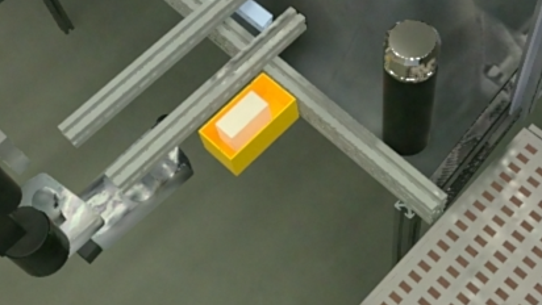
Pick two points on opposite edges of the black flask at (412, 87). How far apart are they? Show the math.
Actual size ~ 6.4 cm
Edges: (383, 87), (435, 88)
Size in pixels = sqrt((435 - 383)**2 + (88 - 87)**2) = 52 px
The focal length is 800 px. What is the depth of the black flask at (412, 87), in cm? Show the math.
Depth = focal length * actual size / size in pixels = 800 * 6.4 / 52 = 98.5 cm
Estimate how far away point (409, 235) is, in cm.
118.5
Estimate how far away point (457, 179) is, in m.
1.105
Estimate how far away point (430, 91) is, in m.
0.984
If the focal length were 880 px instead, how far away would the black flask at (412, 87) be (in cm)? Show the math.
Depth = focal length * actual size / size in pixels = 880 * 6.4 / 52 = 108.3 cm
